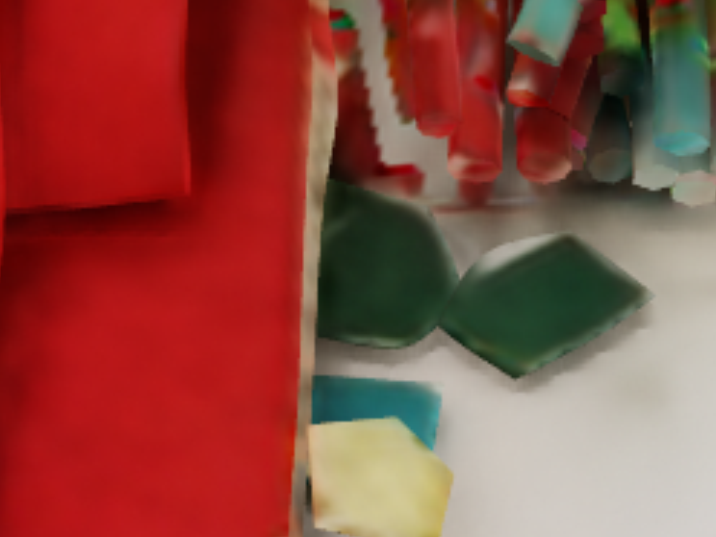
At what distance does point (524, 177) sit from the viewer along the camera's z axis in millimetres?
358

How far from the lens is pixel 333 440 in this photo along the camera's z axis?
0.328 m

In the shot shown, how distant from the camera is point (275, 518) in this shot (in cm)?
32.7

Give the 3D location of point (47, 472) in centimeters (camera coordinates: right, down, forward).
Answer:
(-3.5, 2.3, 33.7)

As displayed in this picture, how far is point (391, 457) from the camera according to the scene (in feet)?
1.072

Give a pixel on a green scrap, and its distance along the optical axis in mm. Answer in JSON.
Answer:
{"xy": [593, 295], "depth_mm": 352}

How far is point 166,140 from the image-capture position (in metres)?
0.350

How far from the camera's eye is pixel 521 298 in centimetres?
35.3

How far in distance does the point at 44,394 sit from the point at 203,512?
2.7 cm

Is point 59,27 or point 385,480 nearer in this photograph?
point 385,480

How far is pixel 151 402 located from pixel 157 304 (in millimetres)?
13

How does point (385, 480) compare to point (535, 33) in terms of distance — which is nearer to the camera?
point (385, 480)

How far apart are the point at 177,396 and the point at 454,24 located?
6.1cm

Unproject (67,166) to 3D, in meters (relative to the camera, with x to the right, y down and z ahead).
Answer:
(-0.035, -0.012, 0.355)

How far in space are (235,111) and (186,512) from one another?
5.5 centimetres

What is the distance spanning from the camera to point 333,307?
0.359 metres

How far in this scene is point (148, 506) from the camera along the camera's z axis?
1.087 ft
